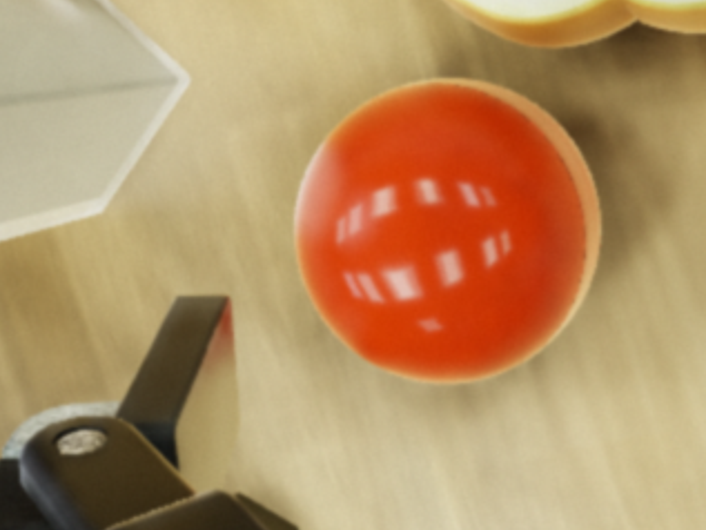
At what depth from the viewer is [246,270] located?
284 mm

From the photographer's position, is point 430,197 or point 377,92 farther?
point 377,92

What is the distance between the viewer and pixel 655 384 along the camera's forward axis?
249 mm

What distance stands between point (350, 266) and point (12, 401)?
14.4 centimetres

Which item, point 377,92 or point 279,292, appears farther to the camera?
point 279,292

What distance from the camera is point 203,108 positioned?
11.00 inches

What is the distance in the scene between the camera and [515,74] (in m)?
0.248

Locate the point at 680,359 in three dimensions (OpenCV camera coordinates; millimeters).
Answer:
(68, 20, 246)

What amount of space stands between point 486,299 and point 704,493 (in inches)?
3.12

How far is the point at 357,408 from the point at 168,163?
0.237 feet

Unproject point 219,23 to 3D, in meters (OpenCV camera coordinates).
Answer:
(-0.030, -0.054, 0.273)

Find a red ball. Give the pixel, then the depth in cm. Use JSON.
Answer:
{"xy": [593, 234], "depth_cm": 21.9}

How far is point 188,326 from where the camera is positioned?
0.157 m

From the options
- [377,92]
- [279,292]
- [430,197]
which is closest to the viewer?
[430,197]

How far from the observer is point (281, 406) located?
28.8 centimetres

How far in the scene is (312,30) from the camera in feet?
0.867

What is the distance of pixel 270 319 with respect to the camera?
28.4 centimetres

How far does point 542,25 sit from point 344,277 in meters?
0.056
